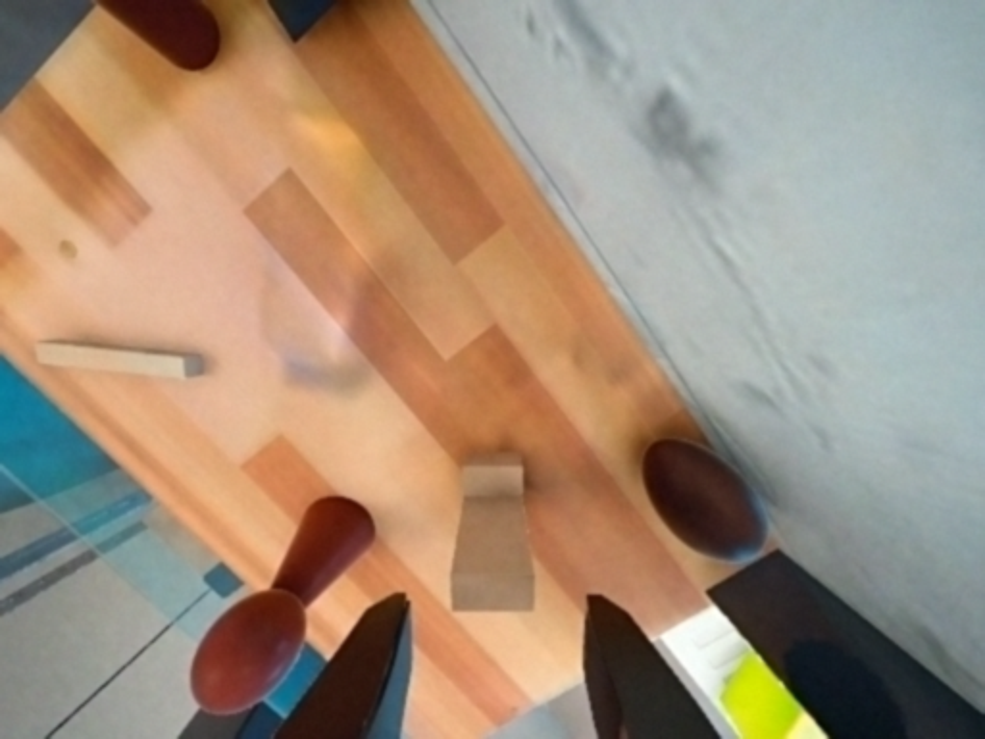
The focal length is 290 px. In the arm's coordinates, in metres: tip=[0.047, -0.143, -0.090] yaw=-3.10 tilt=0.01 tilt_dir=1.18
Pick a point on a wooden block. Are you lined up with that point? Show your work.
Wooden block: pixel (497, 528)
Where the gripper would land: (496, 586)
Error right in the image ~ 0.000 m
Error up in the image ~ 0.004 m
Image right, in the arm's axes = (cos(yaw), sin(yaw)) = (cos(-3.10), sin(-3.10)) = (-0.999, -0.042)
Image up, in the arm's axes = (-sin(yaw), cos(yaw)) = (0.042, -0.999)
Move = error right * image right + error up * image up = 0.000 * (-0.999, -0.042) + 0.004 * (0.042, -0.999) = (0.000, -0.004) m
Target = tip + move = (0.047, -0.143) + (0.000, -0.004) = (0.047, -0.147) m
Distance to move = sqrt(0.000**2 + (-0.004)**2) = 0.004 m
Lined up (within 0.02 m)? 0.004 < 0.02, so yes
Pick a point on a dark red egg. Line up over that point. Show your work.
Dark red egg: pixel (680, 499)
Where the gripper would land: (496, 586)
Error right in the image ~ 0.074 m
Error up in the image ~ 0.014 m
Image right, in the arm's axes = (cos(yaw), sin(yaw)) = (cos(-3.10), sin(-3.10)) = (-0.999, -0.042)
Image up, in the arm's axes = (-sin(yaw), cos(yaw)) = (0.042, -0.999)
Move = error right * image right + error up * image up = 0.074 * (-0.999, -0.042) + 0.014 * (0.042, -0.999) = (-0.073, -0.017) m
Target = tip + move = (0.047, -0.143) + (-0.073, -0.017) = (-0.026, -0.160) m
Distance to move = sqrt((-0.073)**2 + (-0.017)**2) = 0.075 m
Lined up before the move (within 0.02 m)? 0.075 >= 0.02, so no
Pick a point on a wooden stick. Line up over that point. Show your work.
Wooden stick: pixel (70, 351)
Where the gripper would land: (496, 586)
Error right in the image ~ -0.189 m
Error up in the image ~ 0.073 m
Image right, in the arm's axes = (cos(yaw), sin(yaw)) = (cos(-3.10), sin(-3.10)) = (-0.999, -0.042)
Image up, in the arm's axes = (-sin(yaw), cos(yaw)) = (0.042, -0.999)
Move = error right * image right + error up * image up = -0.189 * (-0.999, -0.042) + 0.073 * (0.042, -0.999) = (0.192, -0.065) m
Target = tip + move = (0.047, -0.143) + (0.192, -0.065) = (0.239, -0.208) m
Distance to move = sqrt(0.192**2 + (-0.065)**2) = 0.203 m
Lined up before the move (within 0.02 m)? 0.203 >= 0.02, so no
